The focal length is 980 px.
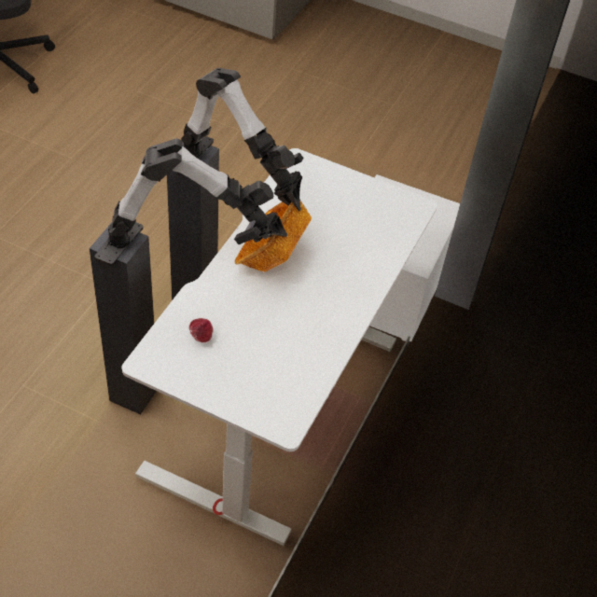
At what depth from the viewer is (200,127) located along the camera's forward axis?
131.80 inches

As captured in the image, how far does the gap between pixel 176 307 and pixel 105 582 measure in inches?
39.61

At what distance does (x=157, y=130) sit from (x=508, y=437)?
2.32m

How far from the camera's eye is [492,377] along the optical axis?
4.06 meters

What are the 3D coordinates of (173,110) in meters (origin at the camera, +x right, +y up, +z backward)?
(-0.639, 0.965, -5.021)

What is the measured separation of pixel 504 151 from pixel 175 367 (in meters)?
1.50

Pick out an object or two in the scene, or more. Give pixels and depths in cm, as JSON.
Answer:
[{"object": "dark red apple", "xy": [199, 328], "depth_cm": 303.9}]

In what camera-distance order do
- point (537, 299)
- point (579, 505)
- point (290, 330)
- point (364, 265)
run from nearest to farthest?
point (290, 330) → point (364, 265) → point (579, 505) → point (537, 299)

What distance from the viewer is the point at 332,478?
3619 mm

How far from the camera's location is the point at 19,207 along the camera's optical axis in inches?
177.00

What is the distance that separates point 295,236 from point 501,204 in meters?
0.99

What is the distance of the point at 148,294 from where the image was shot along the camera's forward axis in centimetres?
342.9

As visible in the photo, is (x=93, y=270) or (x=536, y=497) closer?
(x=93, y=270)

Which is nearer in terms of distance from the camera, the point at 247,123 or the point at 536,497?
the point at 247,123

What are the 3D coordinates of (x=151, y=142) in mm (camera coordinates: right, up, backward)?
(-729, 775, -4851)

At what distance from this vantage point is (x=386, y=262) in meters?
3.37

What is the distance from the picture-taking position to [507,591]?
3454 millimetres

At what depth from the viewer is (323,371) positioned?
3.05 meters
